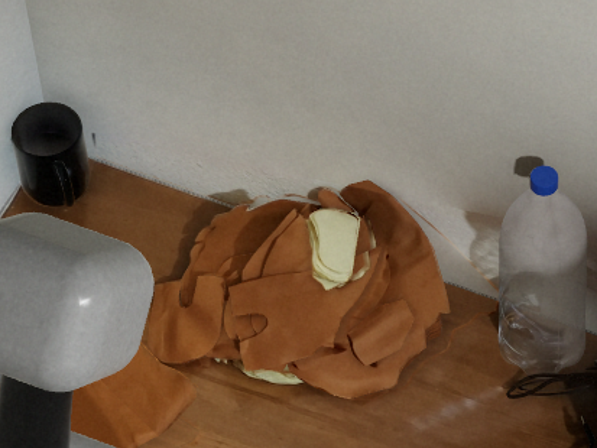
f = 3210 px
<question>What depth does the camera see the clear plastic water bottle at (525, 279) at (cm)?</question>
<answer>It's roughly 353 cm from the lens.</answer>
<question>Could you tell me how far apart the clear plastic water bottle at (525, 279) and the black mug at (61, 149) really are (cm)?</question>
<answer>About 67 cm apart.</answer>
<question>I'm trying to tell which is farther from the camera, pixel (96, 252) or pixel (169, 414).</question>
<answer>Farther: pixel (169, 414)</answer>
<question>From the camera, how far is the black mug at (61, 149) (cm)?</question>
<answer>390 cm.</answer>
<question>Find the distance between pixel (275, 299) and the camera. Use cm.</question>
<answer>Pixel (275, 299) sits about 369 cm away.</answer>
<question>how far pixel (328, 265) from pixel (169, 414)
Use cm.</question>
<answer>I get 25 cm.</answer>
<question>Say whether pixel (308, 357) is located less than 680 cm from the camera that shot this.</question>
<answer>yes</answer>
